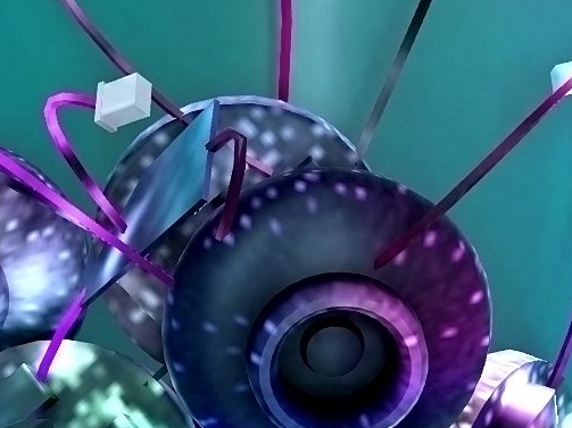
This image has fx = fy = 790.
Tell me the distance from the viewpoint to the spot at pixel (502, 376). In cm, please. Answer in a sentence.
It's about 11.4 centimeters away.
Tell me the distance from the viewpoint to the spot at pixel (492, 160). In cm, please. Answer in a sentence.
It's about 8.8 centimeters away.
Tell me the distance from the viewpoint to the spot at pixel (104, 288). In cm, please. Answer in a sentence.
It's about 10.3 centimeters away.
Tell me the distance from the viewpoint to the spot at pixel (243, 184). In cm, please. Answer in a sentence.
It's about 10.9 centimeters away.
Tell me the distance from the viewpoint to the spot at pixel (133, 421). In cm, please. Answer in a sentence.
It's about 10.5 centimeters away.
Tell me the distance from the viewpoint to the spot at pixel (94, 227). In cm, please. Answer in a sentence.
It's about 9.3 centimeters away.
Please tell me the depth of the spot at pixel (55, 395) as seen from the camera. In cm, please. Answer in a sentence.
The spot at pixel (55, 395) sits about 10.6 centimeters away.
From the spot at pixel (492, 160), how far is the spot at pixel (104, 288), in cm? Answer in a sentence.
The distance is about 5.1 centimeters.
